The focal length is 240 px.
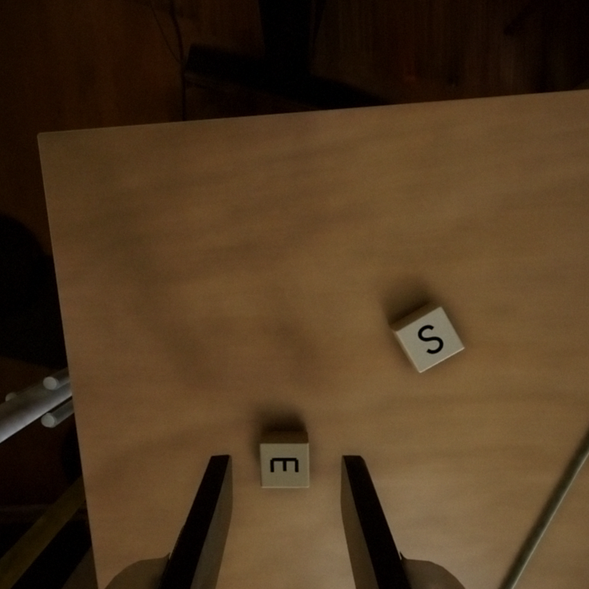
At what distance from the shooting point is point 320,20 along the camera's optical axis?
0.555 m

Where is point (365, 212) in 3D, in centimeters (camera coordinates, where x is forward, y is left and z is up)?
(9.0, -2.6, 3.2)

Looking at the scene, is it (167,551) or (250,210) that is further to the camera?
(167,551)

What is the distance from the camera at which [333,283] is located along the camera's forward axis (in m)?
0.095

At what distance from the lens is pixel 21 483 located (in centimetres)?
96.0

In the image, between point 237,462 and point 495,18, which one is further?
point 495,18

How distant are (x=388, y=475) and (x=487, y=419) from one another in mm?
46

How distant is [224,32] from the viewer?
2.288 ft

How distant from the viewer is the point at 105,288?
9.4 cm

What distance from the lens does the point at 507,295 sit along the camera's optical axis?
9.6 cm

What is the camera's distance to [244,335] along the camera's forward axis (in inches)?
3.85

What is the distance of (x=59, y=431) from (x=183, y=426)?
1248 millimetres

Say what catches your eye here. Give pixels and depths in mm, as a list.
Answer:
- dark yellow strip (50, 520): 688 mm
- letter tile (283, 472): 100 mm

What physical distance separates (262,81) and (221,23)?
0.329 metres

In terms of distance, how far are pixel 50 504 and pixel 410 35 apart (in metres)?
2.079

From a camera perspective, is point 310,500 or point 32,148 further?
point 32,148

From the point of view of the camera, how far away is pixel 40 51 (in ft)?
2.295

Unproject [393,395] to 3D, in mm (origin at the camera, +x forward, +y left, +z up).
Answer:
(103, -39, -39)
